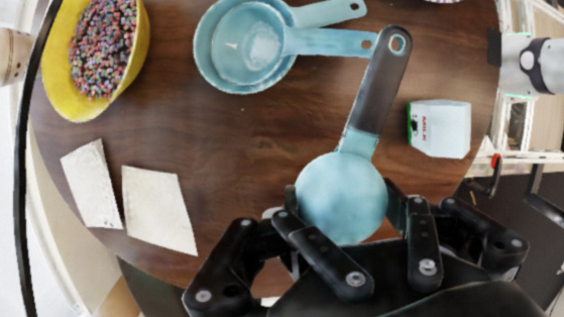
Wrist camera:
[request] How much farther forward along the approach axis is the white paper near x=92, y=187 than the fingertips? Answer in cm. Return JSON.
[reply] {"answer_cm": 11.1}
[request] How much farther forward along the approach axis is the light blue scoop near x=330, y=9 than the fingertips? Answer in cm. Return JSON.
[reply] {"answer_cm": 5.7}
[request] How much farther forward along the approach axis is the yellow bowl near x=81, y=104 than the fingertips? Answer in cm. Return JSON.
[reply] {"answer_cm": 7.3}
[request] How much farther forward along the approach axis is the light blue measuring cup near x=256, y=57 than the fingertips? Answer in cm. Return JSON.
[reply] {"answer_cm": 9.0}
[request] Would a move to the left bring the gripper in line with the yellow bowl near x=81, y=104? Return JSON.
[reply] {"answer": true}
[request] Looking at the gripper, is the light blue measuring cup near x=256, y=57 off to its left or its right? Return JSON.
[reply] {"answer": "left"}
